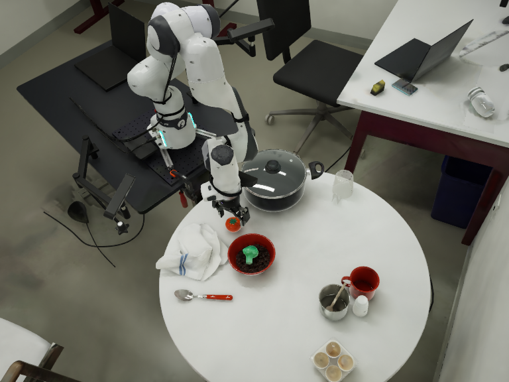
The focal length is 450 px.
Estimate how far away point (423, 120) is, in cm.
196.2
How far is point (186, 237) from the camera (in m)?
1.604
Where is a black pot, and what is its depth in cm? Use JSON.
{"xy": [272, 206], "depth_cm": 163.0}
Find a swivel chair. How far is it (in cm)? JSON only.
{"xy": [319, 76], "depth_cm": 263.4}
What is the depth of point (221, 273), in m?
1.532
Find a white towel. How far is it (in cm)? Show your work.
Location: (199, 264)
Endpoints: (182, 275), (213, 230)
Size in the image = sqrt((213 - 182)^2 + (275 - 230)^2) = 55 px
Real size ≈ 20.1 cm
Distance = focal length * real size / size in the image = 450 * 20.1 / 55 = 164.5 cm
